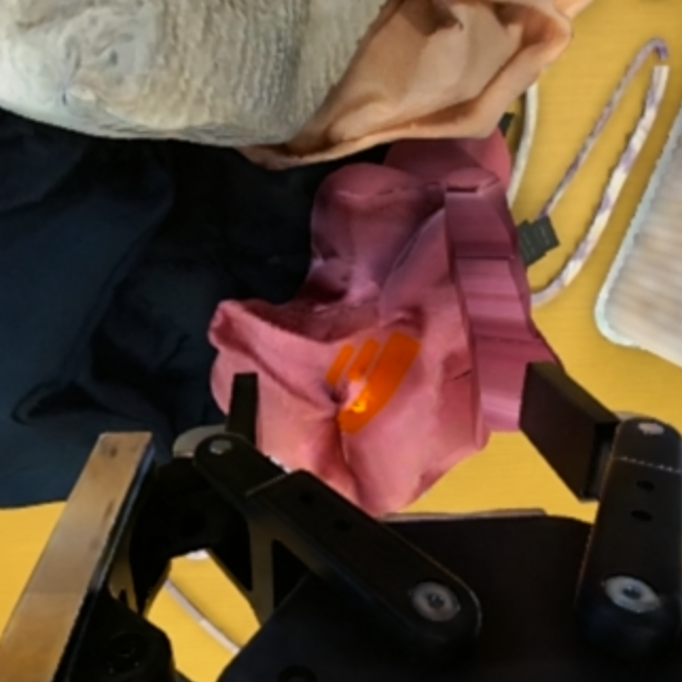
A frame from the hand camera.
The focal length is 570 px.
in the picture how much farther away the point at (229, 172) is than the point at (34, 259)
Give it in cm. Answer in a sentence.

Depth-wise, the point at (229, 172) exceeds the point at (34, 259) by 5.2 cm.

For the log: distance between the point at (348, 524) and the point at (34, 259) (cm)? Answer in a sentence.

From the point at (348, 524) to the point at (34, 259) it is 17.9 cm.

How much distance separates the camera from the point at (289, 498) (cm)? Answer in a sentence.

Along the camera's viewing axis, the point at (289, 498) is 9.2 cm out.

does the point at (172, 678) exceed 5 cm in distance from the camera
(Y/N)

Y

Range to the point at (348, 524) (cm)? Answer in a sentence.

From the look of it, the point at (348, 524) is 8.8 cm from the camera.

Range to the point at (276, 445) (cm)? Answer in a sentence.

The point at (276, 445) appears at a camera distance of 23.4 cm.

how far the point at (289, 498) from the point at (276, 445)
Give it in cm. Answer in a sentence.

Taking depth into account, the point at (289, 498) and the point at (276, 445) are 14.4 cm apart.

